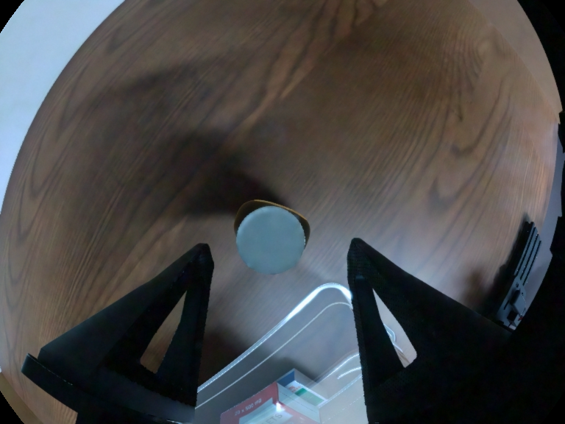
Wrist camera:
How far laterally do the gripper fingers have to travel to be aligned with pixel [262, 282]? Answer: Probably 1.6 centimeters to the left.
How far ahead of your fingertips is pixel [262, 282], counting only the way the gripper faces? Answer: 6.3 centimeters along the approach axis.
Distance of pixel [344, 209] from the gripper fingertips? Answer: Estimated at 12.9 centimeters.
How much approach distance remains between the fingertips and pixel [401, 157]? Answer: 13.3 centimeters from the fingertips.
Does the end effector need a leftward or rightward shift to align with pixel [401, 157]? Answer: I'm going with right.
